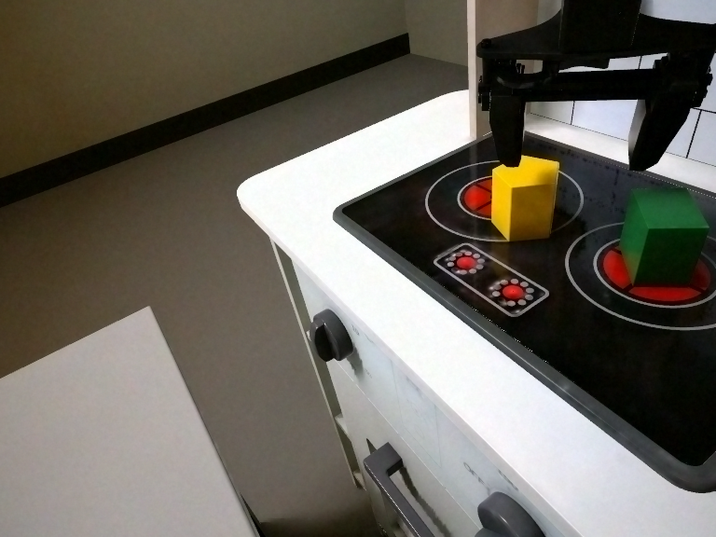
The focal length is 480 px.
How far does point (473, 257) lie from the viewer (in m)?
0.294

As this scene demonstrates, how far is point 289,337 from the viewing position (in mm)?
1052

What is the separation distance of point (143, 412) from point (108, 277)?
3.581ft

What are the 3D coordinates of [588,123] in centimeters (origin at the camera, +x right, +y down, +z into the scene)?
(19.4, -12.2, 40.1)

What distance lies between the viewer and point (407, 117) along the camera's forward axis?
1.593 ft

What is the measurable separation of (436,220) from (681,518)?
0.211 metres

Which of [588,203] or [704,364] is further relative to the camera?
[588,203]

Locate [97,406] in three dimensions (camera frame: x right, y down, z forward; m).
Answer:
(-0.224, 0.119, 0.411)

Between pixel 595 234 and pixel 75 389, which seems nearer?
pixel 595 234

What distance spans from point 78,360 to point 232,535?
256mm

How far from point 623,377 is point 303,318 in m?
0.360

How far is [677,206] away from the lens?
0.785 feet

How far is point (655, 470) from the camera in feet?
0.604

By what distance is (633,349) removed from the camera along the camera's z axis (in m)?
0.224

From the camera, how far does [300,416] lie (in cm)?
88.9

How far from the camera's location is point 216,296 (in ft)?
3.946

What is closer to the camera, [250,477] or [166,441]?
[166,441]
